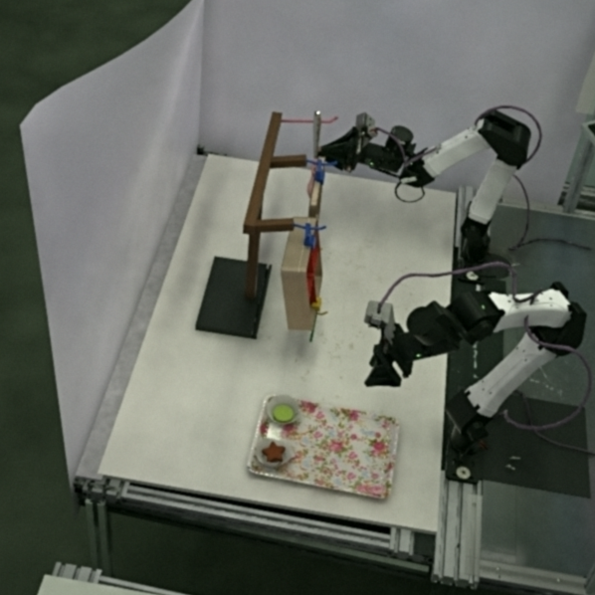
Q1. For this image, is the stand seen at column 242, row 282 less than 6 m away from the camera? Write 1 for yes and 0 for no.
A1. 1

Q2. For this image, is the cookie tin box seen at column 298, row 258 less than 1 m away from the camera? Write 1 for yes and 0 for no.
A2. 0

Q3. For this image, is the point at column 109, row 412 less than 1 m away from the camera? Write 1 for yes and 0 for no.
A3. 0

Q4. For this image, is the point at column 486, row 40 less than 1 m away from the camera? Write 1 for yes and 0 for no.
A4. 0

Q5. For this image, is the point at column 165, row 455 less than 1 m away from the camera? Write 1 for yes and 0 for no.
A5. 0

Q6. For this image, is the point at column 213, row 433 less than 1 m away from the camera? Write 1 for yes and 0 for no.
A6. 0

Q7. Find the real distance, not the image one, between the stand seen at column 242, row 282 and the cookie tin box seen at column 298, row 258. In m, please. Tell me briefly.
A7. Close to 0.39 m.

